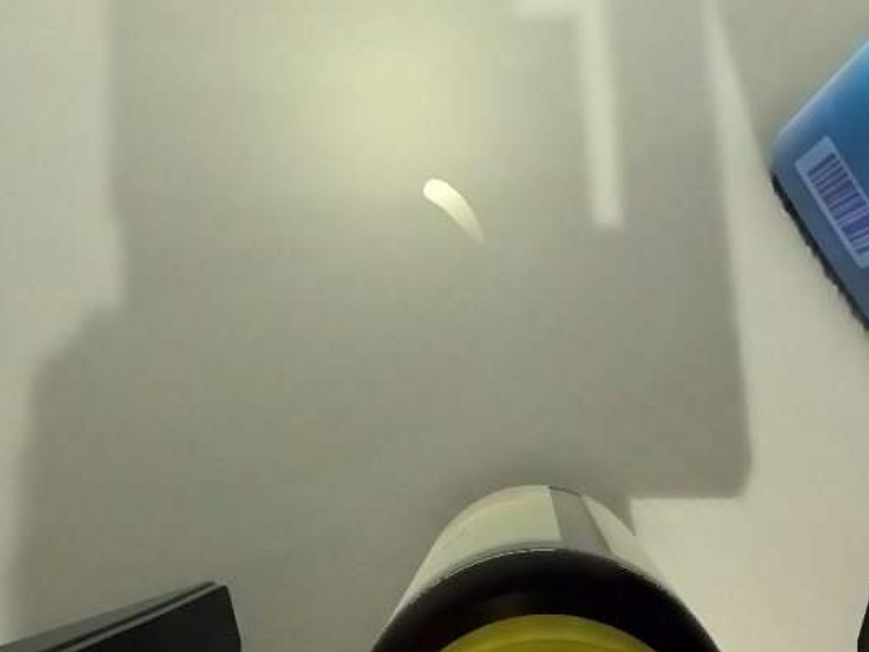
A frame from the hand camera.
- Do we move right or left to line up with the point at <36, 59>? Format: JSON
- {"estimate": "left"}
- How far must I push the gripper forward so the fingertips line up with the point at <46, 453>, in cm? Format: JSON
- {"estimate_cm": 7.5}
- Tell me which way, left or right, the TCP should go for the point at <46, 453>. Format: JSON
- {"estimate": "left"}
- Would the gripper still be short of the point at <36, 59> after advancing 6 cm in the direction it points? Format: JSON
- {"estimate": true}
